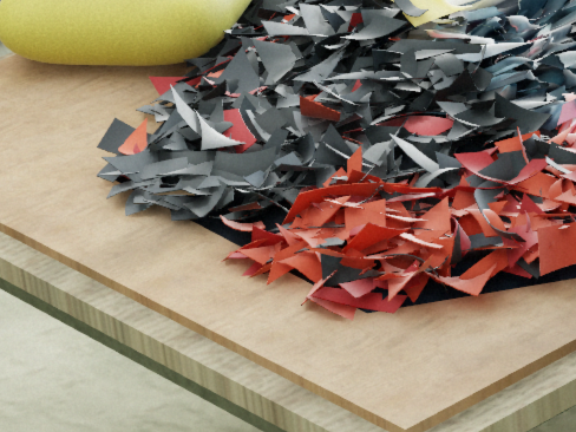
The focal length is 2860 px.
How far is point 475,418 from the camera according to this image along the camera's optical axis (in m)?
3.723

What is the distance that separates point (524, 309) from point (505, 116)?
0.494 meters

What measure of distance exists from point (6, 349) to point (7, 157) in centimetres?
106.6

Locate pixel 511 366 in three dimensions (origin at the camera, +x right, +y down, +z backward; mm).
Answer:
(297, 200, -3799)

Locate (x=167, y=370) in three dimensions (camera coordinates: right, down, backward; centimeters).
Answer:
(-17.6, 22.4, -414.7)

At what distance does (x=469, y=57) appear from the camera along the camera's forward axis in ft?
14.733

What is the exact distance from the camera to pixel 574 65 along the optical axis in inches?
176.66

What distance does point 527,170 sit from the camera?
13.715ft

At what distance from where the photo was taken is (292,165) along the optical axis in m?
4.229

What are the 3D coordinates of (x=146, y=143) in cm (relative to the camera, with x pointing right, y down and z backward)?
(-22.2, -11.4, -448.7)

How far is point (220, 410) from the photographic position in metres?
5.276

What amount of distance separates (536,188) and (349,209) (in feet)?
0.896

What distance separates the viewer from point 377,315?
3967mm

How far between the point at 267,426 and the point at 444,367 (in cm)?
30.2

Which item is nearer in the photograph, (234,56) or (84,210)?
(84,210)

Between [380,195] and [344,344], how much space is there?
34.1 cm

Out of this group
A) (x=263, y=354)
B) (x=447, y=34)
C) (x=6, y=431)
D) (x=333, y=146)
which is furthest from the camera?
(x=6, y=431)

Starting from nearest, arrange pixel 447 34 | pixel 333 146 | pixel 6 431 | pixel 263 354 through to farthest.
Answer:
1. pixel 263 354
2. pixel 333 146
3. pixel 447 34
4. pixel 6 431

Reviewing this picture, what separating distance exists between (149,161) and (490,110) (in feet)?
1.745

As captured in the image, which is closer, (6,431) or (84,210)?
(84,210)

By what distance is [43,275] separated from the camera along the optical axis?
4.231 m

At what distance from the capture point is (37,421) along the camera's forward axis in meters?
5.314

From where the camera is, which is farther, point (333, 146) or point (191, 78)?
point (191, 78)
